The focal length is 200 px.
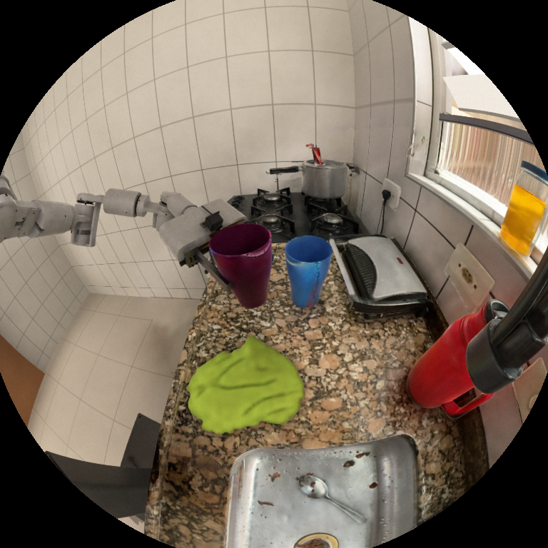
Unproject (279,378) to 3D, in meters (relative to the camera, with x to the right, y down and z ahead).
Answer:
(0.009, 0.174, 0.303)

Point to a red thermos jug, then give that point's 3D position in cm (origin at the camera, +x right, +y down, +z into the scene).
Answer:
[424,389], at (23.2, 17.7, 21.0)

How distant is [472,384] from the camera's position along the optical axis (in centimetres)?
13.8

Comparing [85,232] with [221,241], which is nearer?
[221,241]

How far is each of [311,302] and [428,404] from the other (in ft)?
1.040

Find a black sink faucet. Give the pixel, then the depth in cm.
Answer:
(484, 347), 6.9 cm

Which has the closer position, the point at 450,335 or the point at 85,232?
the point at 450,335

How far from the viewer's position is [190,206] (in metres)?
0.389

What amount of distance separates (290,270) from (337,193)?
565mm

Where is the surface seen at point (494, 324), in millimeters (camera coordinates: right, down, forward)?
(151, 34, 73)

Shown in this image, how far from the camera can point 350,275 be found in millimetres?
464

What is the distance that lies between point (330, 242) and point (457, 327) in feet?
1.221

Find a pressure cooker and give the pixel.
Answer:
(318, 178)

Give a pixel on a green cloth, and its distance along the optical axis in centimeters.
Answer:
(228, 392), 27.8 centimeters

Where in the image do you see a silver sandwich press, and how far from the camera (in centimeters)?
(399, 290), 34.5 centimeters

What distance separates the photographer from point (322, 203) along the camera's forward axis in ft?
2.775

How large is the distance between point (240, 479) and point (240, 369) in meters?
0.246

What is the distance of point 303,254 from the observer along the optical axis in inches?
17.07

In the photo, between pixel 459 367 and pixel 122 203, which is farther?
pixel 122 203

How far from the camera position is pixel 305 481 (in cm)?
24.3

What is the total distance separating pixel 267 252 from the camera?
277 millimetres

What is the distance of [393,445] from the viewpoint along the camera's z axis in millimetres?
245

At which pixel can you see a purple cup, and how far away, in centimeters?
(242, 237), 33.6 centimeters
